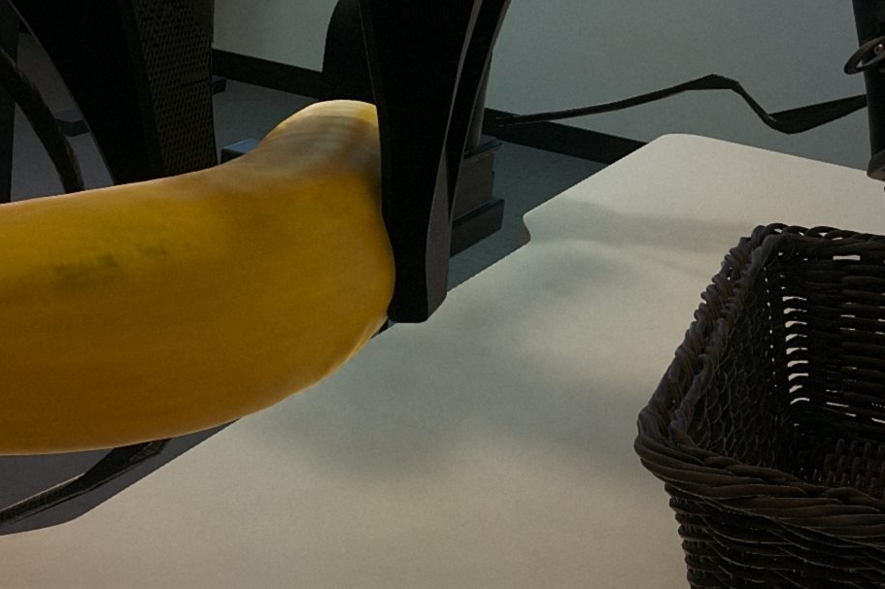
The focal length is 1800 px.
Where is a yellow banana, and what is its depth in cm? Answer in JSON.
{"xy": [14, 296], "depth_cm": 24.6}
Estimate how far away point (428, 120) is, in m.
0.30
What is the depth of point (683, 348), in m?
0.63
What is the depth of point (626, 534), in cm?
71.2
